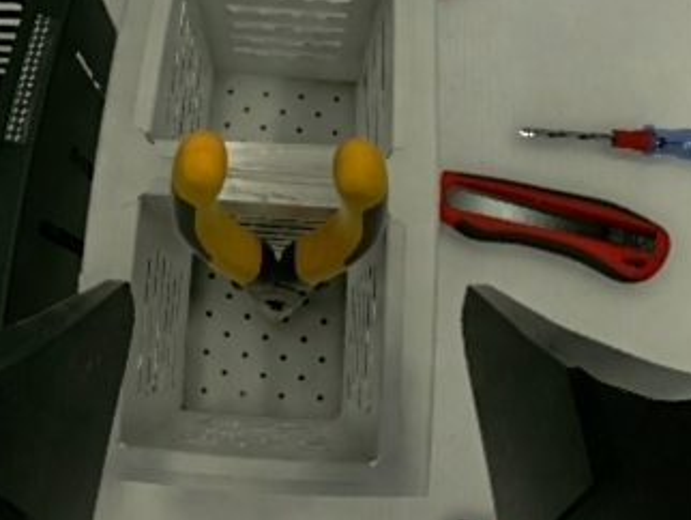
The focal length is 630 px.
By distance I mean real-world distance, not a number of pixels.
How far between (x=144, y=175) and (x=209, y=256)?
3.2cm

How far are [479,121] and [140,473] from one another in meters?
0.26

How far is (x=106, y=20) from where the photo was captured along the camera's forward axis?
0.758 feet

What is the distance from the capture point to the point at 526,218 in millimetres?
325

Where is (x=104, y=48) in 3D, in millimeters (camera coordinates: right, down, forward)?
(-99, -85, 235)

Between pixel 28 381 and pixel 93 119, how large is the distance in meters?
0.17

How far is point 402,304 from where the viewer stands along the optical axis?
0.19m

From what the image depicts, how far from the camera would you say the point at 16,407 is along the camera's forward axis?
0.278 feet

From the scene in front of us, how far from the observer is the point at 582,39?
0.36 m

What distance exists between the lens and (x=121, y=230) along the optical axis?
180 millimetres

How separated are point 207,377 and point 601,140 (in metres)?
0.25

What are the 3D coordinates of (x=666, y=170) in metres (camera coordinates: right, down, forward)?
(0.197, -0.051, 0.351)

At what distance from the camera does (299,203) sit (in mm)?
187

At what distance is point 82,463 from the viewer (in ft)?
0.37

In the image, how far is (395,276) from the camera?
188 mm

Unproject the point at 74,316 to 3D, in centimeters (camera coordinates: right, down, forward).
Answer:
(-5.1, 1.2, 11.2)
